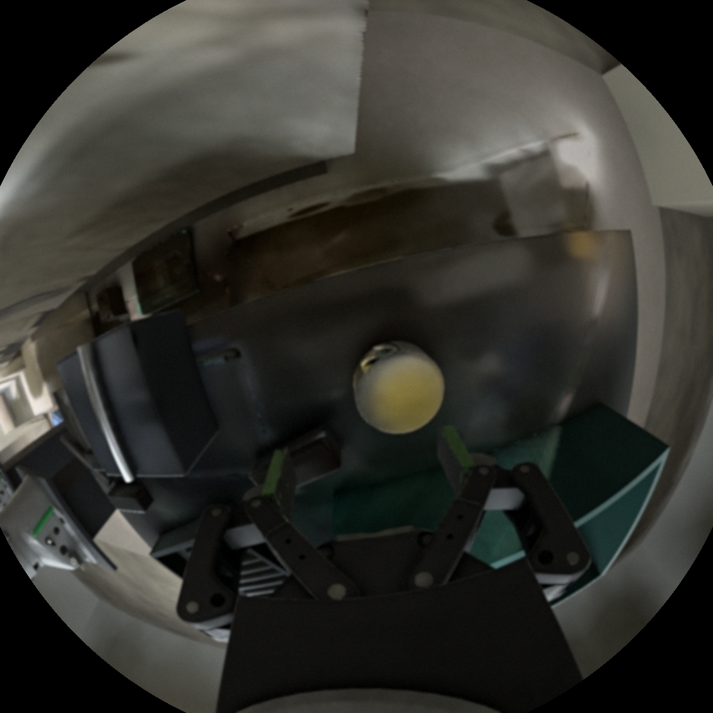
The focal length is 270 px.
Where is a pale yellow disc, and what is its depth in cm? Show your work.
Location: (386, 387)
Endpoints: (398, 341), (398, 433)
Size in the image = 433 − 341 = 92 px
Actual size ≈ 6.9 cm
Distance from the camera = focal length × actual size / size in the image = 270 × 6.9 / 92 = 20.2 cm
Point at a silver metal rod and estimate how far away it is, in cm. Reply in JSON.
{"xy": [105, 409], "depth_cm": 13.4}
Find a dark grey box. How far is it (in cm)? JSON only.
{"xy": [150, 426], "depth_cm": 14.7}
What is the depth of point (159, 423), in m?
0.147
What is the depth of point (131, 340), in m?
0.131
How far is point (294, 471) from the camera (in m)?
0.146
